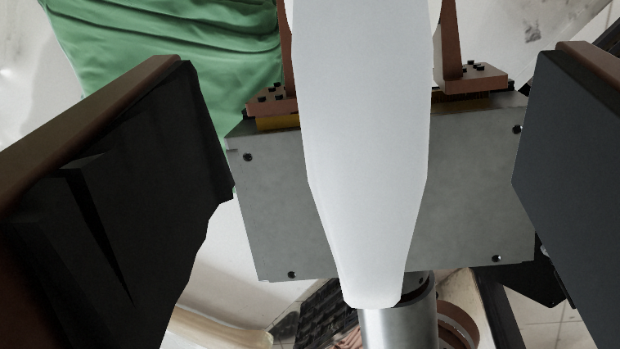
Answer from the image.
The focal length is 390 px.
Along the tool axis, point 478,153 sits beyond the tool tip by 9.2 centimetres.
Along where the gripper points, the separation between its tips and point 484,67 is 12.4 centimetres.
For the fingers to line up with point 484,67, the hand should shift 5.9 centimetres right.
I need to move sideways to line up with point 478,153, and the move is 5.3 centimetres right.
